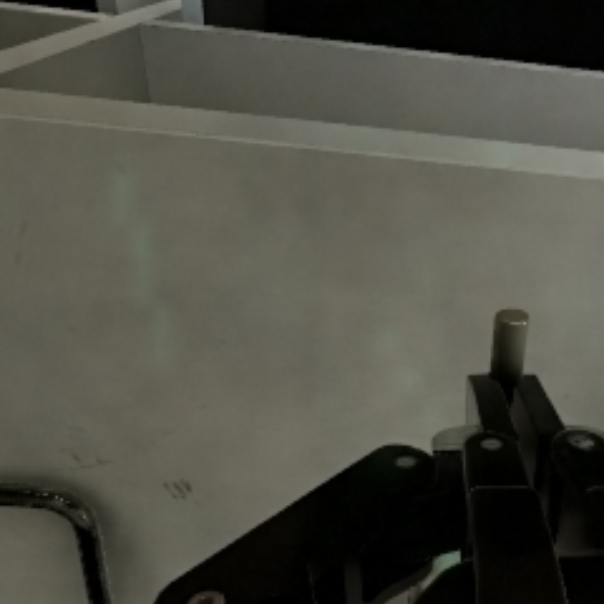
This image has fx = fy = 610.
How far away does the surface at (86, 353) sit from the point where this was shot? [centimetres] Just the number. 24.8
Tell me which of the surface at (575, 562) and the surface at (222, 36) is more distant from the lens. surface at (222, 36)
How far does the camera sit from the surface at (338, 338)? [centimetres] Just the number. 22.8
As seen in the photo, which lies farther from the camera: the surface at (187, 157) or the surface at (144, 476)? surface at (144, 476)
